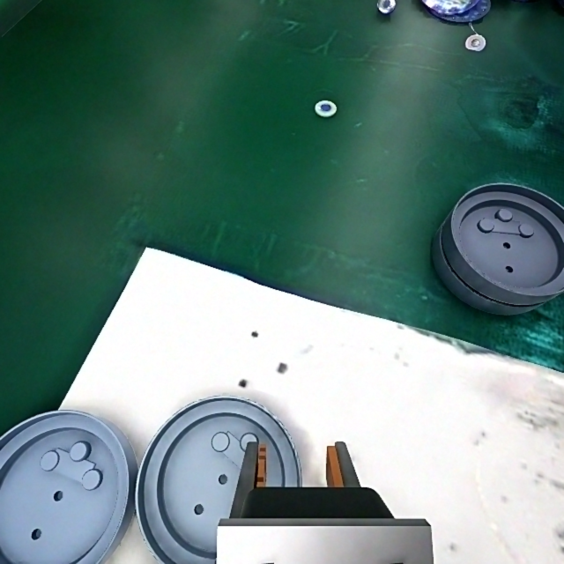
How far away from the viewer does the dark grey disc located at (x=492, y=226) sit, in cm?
18.1 centimetres.
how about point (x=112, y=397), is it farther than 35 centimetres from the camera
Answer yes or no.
No.
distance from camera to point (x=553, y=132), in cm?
23.6 centimetres.
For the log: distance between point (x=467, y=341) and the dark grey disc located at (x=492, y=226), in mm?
60 millimetres.
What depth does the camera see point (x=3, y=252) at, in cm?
19.7 centimetres.
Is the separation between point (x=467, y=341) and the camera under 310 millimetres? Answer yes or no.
Yes.
